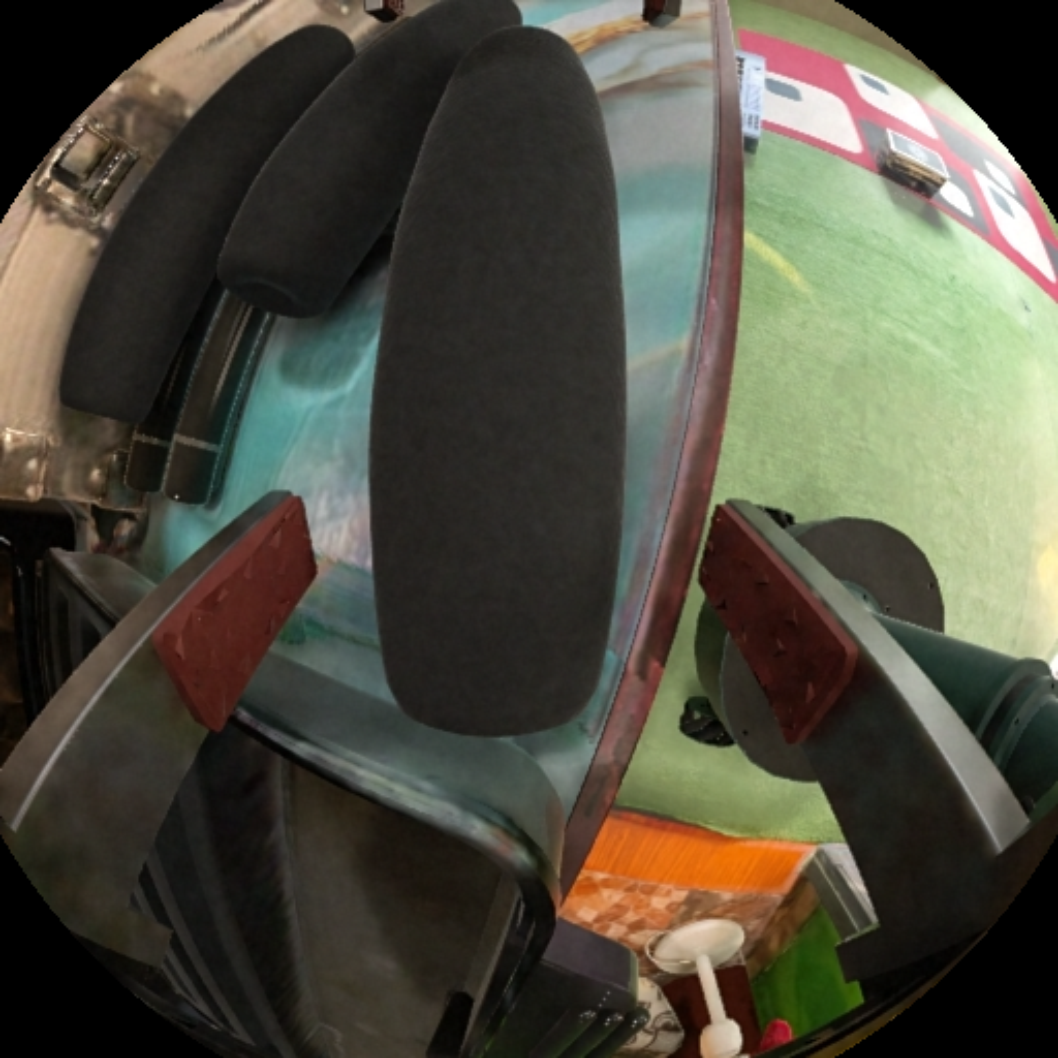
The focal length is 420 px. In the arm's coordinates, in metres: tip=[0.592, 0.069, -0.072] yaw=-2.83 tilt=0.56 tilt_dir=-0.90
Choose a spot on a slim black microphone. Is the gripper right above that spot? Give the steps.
Slim black microphone: pixel (242, 323)
Where the gripper would land: (511, 540)
Error right in the picture ≈ -0.111 m
Error up in the picture ≈ 0.079 m
Picture right, in the arm's axes = (cos(yaw), sin(yaw)) = (cos(-2.83), sin(-2.83)) = (-0.952, -0.307)
Picture up, in the arm's axes = (-sin(yaw), cos(yaw)) = (0.307, -0.952)
Move = error right × picture right + error up × picture up = -0.111 × (-0.952, -0.307) + 0.079 × (0.307, -0.952) = (0.130, -0.041) m
Target = tip + move = (0.592, 0.069) + (0.130, -0.041) = (0.722, 0.028) m
Distance to move = √(0.130² + (-0.041)²) = 0.136 m
Lined up (within 0.02 m)? 0.136 ≥ 0.02, so no
